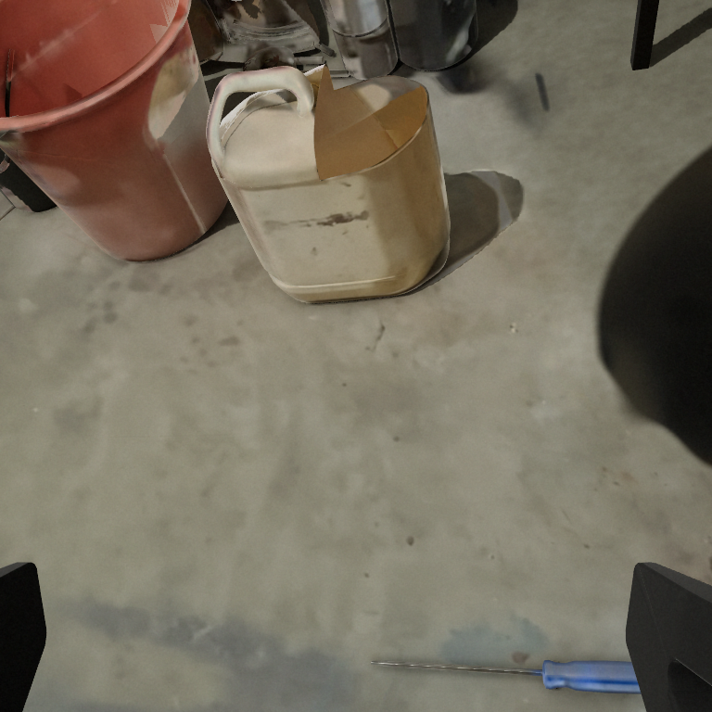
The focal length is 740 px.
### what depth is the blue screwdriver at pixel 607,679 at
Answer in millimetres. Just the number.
637

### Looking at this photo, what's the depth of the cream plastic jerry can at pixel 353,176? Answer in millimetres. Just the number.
744

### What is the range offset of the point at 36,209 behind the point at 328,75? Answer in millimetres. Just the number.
343

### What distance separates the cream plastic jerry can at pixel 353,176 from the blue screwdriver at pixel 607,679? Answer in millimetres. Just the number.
517

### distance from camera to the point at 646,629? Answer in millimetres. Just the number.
106

